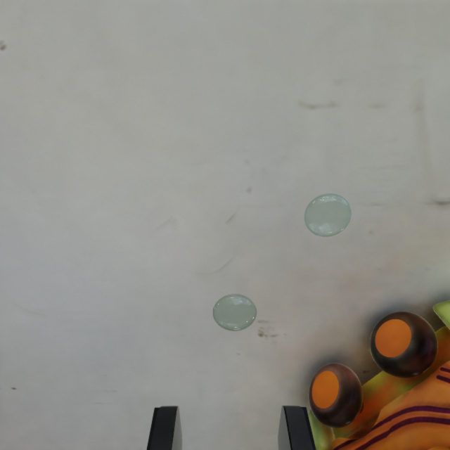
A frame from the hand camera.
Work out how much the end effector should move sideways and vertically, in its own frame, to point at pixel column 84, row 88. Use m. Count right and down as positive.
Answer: [-0.051, -0.100]
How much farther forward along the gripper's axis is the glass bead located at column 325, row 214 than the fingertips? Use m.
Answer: 0.047
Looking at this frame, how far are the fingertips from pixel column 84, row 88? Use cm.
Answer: 12.5
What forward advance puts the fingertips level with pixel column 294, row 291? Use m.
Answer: 0.056
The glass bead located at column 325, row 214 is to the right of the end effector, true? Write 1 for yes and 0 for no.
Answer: 1
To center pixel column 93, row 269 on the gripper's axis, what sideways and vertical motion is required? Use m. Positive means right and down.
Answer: [-0.062, -0.023]
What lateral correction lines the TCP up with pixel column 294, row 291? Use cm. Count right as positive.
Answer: +3.1
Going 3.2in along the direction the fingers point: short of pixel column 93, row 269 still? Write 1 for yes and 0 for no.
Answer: 0
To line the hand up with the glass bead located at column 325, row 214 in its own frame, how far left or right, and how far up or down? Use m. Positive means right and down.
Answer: [+0.037, -0.055]
